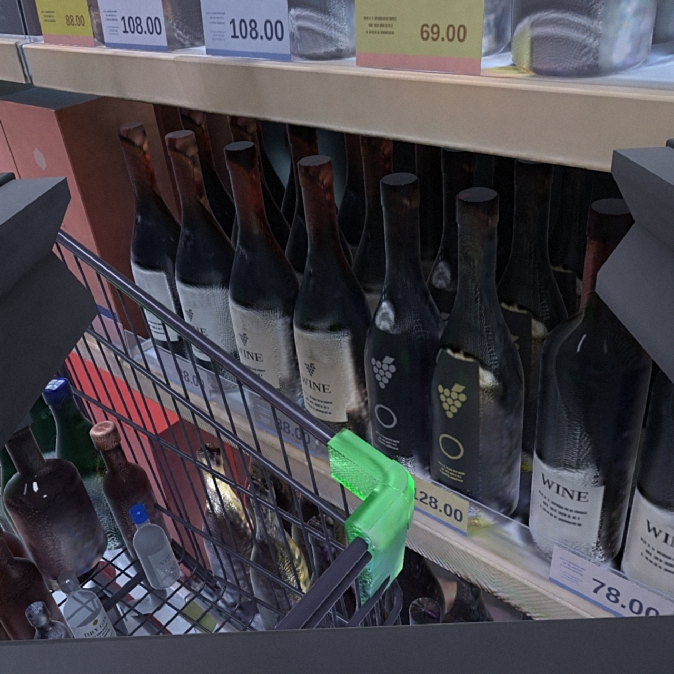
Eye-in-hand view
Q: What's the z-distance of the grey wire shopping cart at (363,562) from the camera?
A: 16.7 inches
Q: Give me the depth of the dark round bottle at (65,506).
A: 24.7 inches
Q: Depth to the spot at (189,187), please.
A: 28.5 inches
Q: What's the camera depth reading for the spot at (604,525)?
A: 21.4 inches
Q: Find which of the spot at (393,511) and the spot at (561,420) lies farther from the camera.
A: the spot at (561,420)
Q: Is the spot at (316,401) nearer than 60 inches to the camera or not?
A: yes
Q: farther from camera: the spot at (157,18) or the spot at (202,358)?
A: the spot at (202,358)
